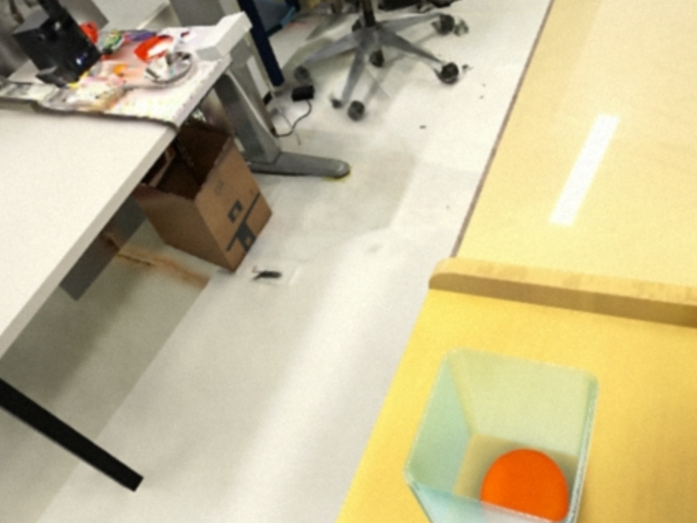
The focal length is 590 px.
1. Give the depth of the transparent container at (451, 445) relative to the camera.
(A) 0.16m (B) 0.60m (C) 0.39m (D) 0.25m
D
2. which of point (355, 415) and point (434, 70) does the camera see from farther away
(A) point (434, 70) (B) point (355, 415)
A
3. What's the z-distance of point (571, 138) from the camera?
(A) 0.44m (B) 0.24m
A
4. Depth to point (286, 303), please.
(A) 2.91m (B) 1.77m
B
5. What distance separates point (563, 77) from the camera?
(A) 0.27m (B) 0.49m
B
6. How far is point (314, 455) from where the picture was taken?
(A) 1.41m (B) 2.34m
A
